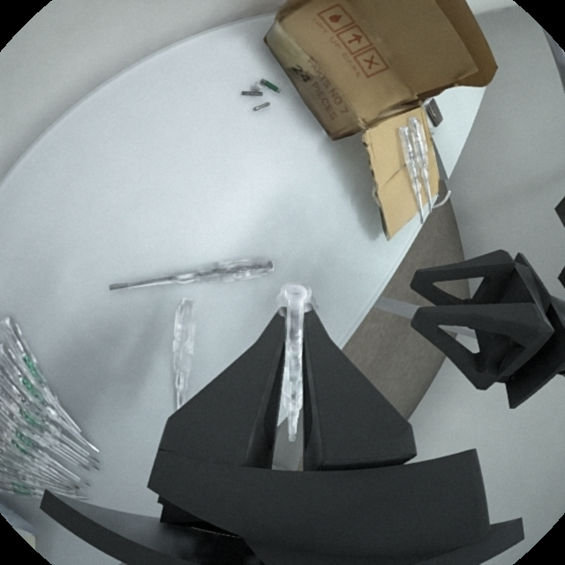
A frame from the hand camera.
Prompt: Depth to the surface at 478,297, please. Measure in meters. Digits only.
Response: 0.146

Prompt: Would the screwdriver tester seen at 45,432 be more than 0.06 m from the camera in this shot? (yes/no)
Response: yes

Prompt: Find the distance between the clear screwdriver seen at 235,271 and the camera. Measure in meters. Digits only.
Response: 0.210

